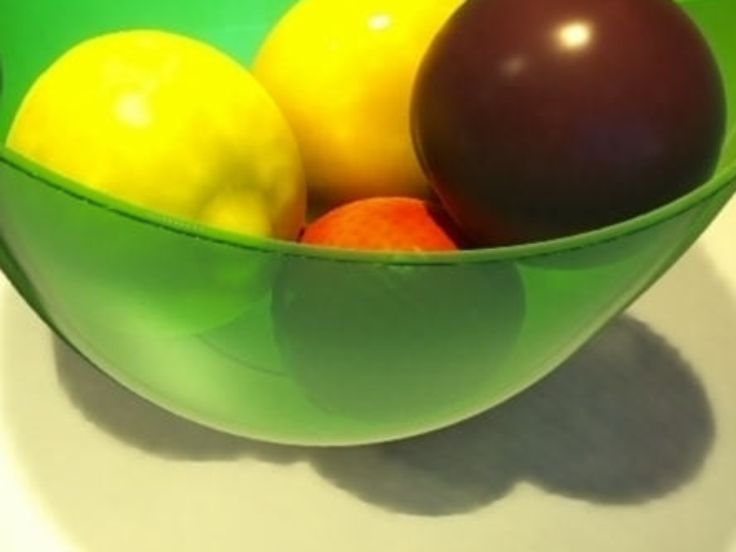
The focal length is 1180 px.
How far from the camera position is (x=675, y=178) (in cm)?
18.2

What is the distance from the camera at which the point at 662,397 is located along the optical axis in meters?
0.245

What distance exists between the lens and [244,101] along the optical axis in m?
0.199

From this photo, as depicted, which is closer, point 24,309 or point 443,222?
point 443,222

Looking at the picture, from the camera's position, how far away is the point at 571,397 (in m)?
0.241

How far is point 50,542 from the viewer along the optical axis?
205 mm

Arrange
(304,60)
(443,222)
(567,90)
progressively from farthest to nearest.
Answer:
(304,60)
(443,222)
(567,90)

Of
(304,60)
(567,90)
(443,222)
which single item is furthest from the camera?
(304,60)

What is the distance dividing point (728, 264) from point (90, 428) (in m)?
0.150

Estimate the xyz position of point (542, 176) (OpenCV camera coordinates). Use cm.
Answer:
(2.7, -1.5, 18.0)

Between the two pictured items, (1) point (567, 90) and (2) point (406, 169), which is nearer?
(1) point (567, 90)

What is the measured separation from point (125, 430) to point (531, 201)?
90 mm

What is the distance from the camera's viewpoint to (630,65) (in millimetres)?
177

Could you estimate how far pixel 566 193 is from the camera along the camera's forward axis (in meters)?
0.181

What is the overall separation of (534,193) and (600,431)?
0.239ft

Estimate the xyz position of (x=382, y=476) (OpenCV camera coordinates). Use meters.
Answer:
(0.003, 0.038, 0.222)

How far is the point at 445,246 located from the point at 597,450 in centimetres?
6.2

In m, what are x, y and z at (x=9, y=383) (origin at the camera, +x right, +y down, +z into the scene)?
(-0.068, 0.020, 0.226)

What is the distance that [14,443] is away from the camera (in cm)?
21.7

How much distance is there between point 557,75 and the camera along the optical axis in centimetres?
17.7

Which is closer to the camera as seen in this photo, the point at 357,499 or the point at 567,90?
the point at 567,90

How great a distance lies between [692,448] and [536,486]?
3.5 cm
